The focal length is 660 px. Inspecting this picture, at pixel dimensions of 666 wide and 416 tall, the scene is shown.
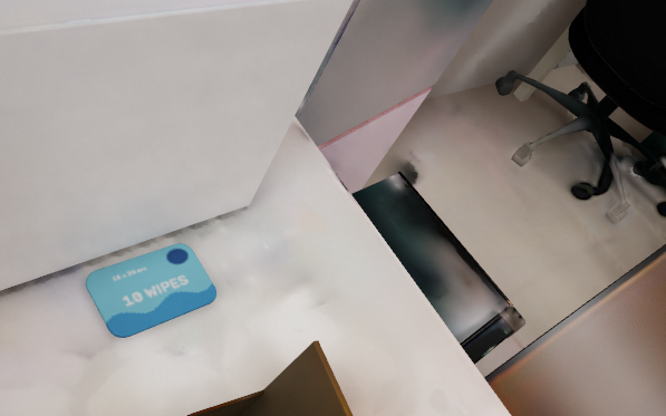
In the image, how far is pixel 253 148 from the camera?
1.754ft

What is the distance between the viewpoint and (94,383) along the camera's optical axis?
48.1 centimetres

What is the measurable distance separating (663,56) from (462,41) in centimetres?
82.1

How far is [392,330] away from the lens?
0.614m

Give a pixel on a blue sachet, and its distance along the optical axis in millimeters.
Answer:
(116, 287), 528 millimeters

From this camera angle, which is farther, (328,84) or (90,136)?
(328,84)

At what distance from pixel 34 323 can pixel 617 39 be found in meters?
1.767

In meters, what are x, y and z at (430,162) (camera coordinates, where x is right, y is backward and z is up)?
(0.293, -2.009, 0.138)

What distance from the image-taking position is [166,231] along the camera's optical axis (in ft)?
1.842

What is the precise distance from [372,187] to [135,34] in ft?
2.638

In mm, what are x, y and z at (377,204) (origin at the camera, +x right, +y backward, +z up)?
(75, -1119, 6)

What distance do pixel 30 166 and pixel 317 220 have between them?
315 millimetres

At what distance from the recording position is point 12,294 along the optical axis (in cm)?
49.6

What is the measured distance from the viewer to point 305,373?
1.295ft

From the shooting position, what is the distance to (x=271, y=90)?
0.480 meters

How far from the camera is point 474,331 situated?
103.7cm

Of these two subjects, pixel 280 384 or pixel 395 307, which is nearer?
pixel 280 384
